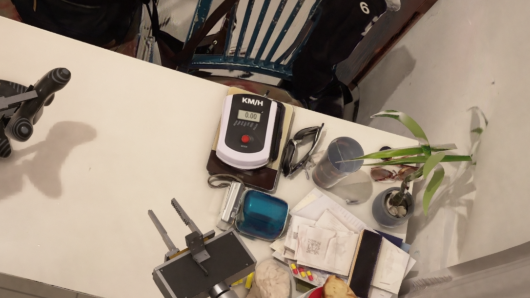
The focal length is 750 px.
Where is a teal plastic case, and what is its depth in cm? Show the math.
Location: (253, 218)
Endpoints: (255, 237), (268, 193)
Span in pixels = √((268 - 255)² + (237 - 193)²) = 46 px
Actual span ≈ 9.2 cm
Distance = focal length × actual span / span in pixels = 750 × 9.2 / 46 = 150.0 cm
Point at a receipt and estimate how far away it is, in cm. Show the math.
Location: (321, 254)
Endpoints: (296, 242), (335, 251)
Span in pixels = √((335 - 296)² + (251 - 242)²) = 40 px
Actual span ≈ 8.1 cm
Distance = focal length × actual span / span in pixels = 750 × 8.1 / 40 = 151.9 cm
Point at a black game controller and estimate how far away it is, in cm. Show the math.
Location: (23, 115)
Endpoints: (8, 137), (57, 67)
Span in pixels = √((57 - 8)² + (137 - 67)²) = 85 px
Actual span ≈ 14.8 cm
Distance = focal length × actual span / span in pixels = 750 × 14.8 / 85 = 130.6 cm
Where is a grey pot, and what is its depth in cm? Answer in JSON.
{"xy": [386, 213], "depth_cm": 154.3}
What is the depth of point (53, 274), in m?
1.43
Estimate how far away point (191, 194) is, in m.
1.54
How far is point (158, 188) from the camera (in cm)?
152.4
